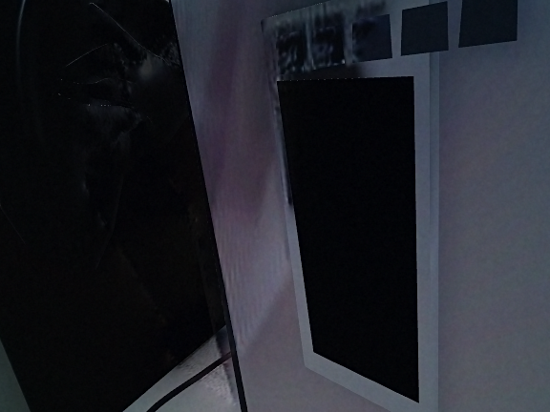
From the camera's viewpoint, the farther of pixel 32,116 and the black rectangular panel located at 379,319 is pixel 32,116.
From where the picture was taken, pixel 403,149 is about 21.6 cm away.
Measured from the camera, pixel 300,52 is 24.1 cm away.
Pixel 20,84 lies at roughly 38.8 cm from the camera.
The distance from the camera to pixel 68,51 is 42.9 cm.
